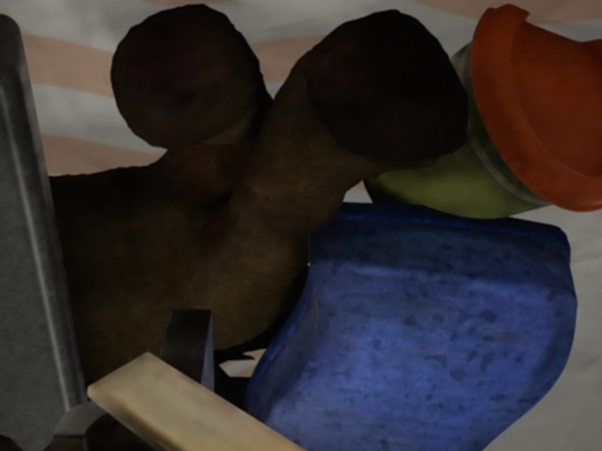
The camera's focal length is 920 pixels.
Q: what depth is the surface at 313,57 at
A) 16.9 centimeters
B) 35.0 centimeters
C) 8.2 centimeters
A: A
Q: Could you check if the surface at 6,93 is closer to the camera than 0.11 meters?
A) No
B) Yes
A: A
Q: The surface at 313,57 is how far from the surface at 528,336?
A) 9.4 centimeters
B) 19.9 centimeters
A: A
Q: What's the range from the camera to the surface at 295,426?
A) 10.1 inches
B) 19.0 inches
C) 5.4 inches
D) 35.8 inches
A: A
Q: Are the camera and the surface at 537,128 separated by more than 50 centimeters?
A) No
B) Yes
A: A
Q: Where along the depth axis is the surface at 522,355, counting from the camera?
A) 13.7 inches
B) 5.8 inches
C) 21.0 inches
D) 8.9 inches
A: D
